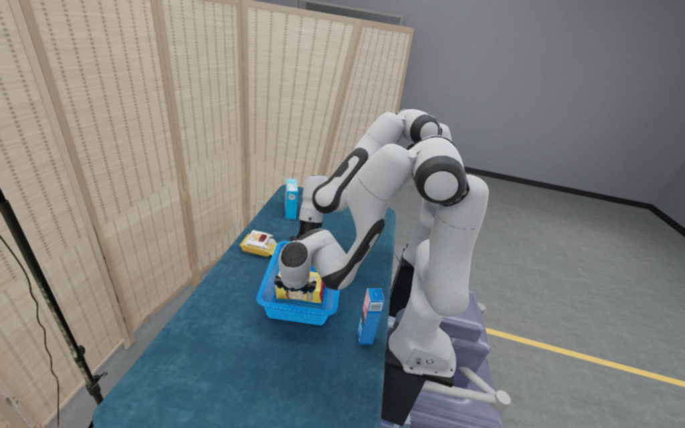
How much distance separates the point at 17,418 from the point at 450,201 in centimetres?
175.9

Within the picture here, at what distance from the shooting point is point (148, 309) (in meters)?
1.821

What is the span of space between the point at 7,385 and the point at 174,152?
3.658 ft

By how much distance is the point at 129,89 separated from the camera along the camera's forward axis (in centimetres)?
132.6

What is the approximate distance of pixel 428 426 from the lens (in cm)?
121.8

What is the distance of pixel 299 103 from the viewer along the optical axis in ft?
6.684

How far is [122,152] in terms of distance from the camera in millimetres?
1378

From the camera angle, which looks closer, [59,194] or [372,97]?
[59,194]

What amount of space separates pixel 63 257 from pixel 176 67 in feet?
3.117

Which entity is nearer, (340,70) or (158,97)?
(158,97)

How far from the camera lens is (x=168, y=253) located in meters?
1.834

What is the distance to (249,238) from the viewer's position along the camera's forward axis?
1.348 metres

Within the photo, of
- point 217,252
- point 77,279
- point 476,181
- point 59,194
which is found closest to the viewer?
point 476,181

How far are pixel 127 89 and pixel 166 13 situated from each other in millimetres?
378

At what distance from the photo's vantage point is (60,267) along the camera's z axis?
4.100 ft

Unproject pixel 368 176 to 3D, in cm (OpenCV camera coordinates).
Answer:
(6.1, -8.7, 73.2)

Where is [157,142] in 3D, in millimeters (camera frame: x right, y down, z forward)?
(-893, -344, 1538)
